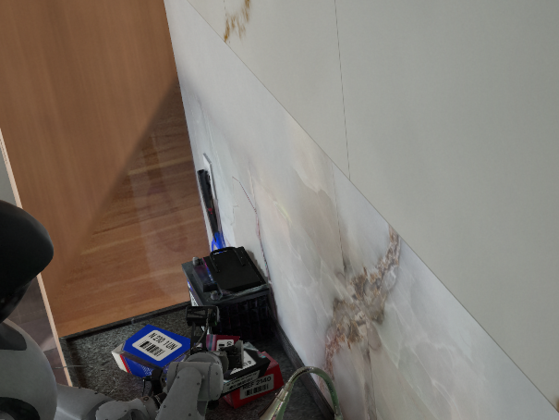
**Give me the depth of the chrome tap located at (278,407). Tell me briefly.**
The z-distance from the camera to the chrome tap located at (278,407) is 2.20 m.

**Distance of pixel (233,15) from the lens? Tell me briefly.**
Measured from the camera, pixel (233,15) is 2.45 m away.

**How far back from the lens is pixel (94,392)? Tell me briefly.**
The camera is separated from pixel (94,392) by 2.58 m.

**Pixel (249,286) is how far from the camera? Tell me briefly.**
The camera sees pixel (249,286) at a depth of 2.83 m.

**Say the depth of pixel (273,67). Tell me briefly.**
The estimated depth of pixel (273,67) from the camera is 2.24 m.

**Give me the range from the camera to pixel (306,33). Tell me briefly.**
The z-distance from the camera to pixel (306,33) is 1.97 m.

